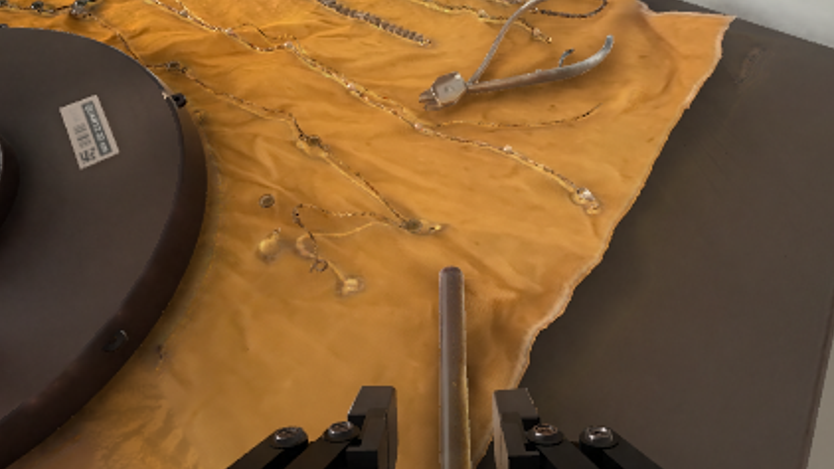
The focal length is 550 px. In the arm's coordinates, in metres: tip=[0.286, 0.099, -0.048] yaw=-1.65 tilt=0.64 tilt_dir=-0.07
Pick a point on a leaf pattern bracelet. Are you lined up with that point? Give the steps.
Leaf pattern bracelet: pixel (406, 34)
Where the gripper would land if it went straight down: (445, 442)
Error right in the picture ≈ -0.019 m
Error up in the picture ≈ 0.190 m
Picture right, in the arm's axes = (cos(yaw), sin(yaw)) = (cos(-1.65), sin(-1.65)) = (-0.079, -0.997)
Picture up, in the arm's axes = (-sin(yaw), cos(yaw)) = (0.997, -0.079)
Move = error right · picture right + error up · picture up = -0.019 · (-0.079, -0.997) + 0.190 · (0.997, -0.079) = (0.191, 0.004) m
Goal = tip + move = (0.286, 0.099) + (0.191, 0.004) = (0.477, 0.103) m
Distance to move = √(0.191² + 0.004²) = 0.191 m
Lined up (within 0.02 m)? 0.191 ≥ 0.02, so no
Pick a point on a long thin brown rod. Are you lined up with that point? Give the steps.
Long thin brown rod: pixel (455, 323)
Where the gripper would land if it went straight down: (445, 442)
Error right in the picture ≈ 0.003 m
Error up in the picture ≈ 0.035 m
Picture right, in the arm's axes = (cos(yaw), sin(yaw)) = (cos(-1.65), sin(-1.65)) = (-0.079, -0.997)
Picture up, in the arm's axes = (-sin(yaw), cos(yaw)) = (0.997, -0.079)
Move = error right · picture right + error up · picture up = 0.003 · (-0.079, -0.997) + 0.035 · (0.997, -0.079) = (0.035, -0.006) m
Goal = tip + move = (0.286, 0.099) + (0.035, -0.006) = (0.321, 0.093) m
Distance to move = √(0.035² + (-0.006)²) = 0.036 m
Lined up (within 0.02 m)? 0.036 ≥ 0.02, so no
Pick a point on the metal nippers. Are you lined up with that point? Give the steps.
Metal nippers: pixel (451, 84)
Where the gripper would land if it went straight down: (445, 442)
Error right in the picture ≈ 0.002 m
Error up in the picture ≈ 0.148 m
Picture right, in the arm's axes = (cos(yaw), sin(yaw)) = (cos(-1.65), sin(-1.65)) = (-0.079, -0.997)
Picture up, in the arm's axes = (-sin(yaw), cos(yaw)) = (0.997, -0.079)
Move = error right · picture right + error up · picture up = 0.002 · (-0.079, -0.997) + 0.148 · (0.997, -0.079) = (0.147, -0.014) m
Goal = tip + move = (0.286, 0.099) + (0.147, -0.014) = (0.433, 0.085) m
Distance to move = √(0.147² + (-0.014)²) = 0.148 m
Lined up (within 0.02 m)? 0.148 ≥ 0.02, so no
